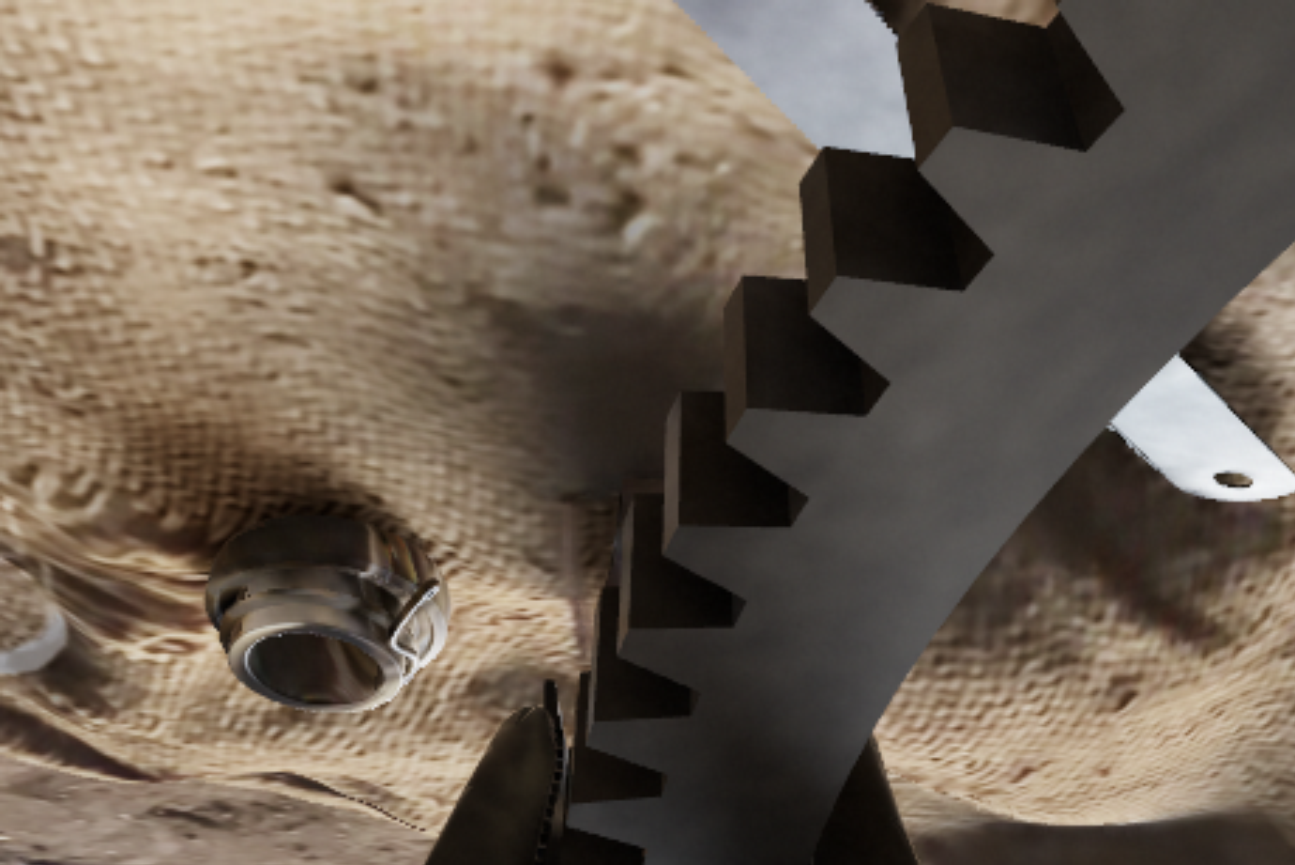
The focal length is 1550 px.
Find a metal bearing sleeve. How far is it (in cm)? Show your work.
Location: (381, 607)
Edges: (208, 614), (449, 614)
Size in pixels = 449 - 208 = 241 px
Physical size: about 5.5 cm
Distance = focal length * physical size / size in pixels = 1550 * 5.5 / 241 = 35.4 cm
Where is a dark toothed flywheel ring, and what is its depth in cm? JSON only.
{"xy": [871, 429], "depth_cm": 6.5}
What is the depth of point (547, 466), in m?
0.320
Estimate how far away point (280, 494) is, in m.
0.343
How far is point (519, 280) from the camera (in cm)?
27.8
